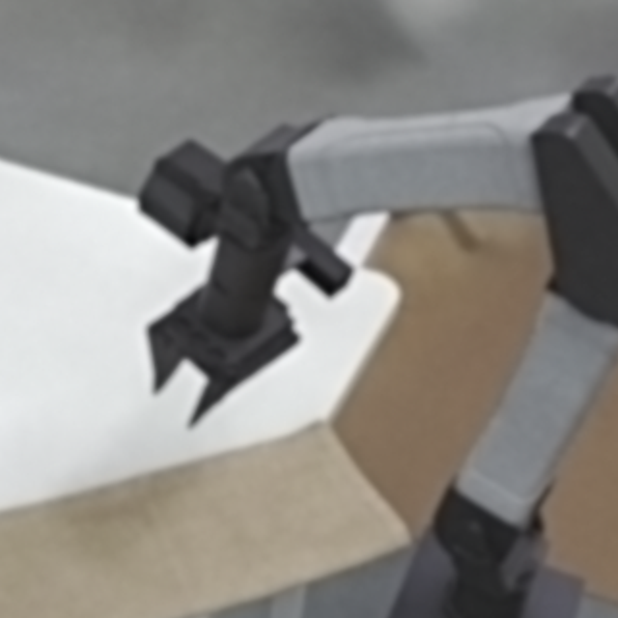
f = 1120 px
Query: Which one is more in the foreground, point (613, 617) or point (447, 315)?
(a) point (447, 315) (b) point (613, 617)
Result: b
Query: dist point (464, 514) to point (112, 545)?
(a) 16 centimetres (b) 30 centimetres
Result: b
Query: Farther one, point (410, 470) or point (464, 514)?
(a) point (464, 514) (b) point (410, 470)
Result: b
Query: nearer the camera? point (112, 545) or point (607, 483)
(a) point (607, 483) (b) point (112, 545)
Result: b
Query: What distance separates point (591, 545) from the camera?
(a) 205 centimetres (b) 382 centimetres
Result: a
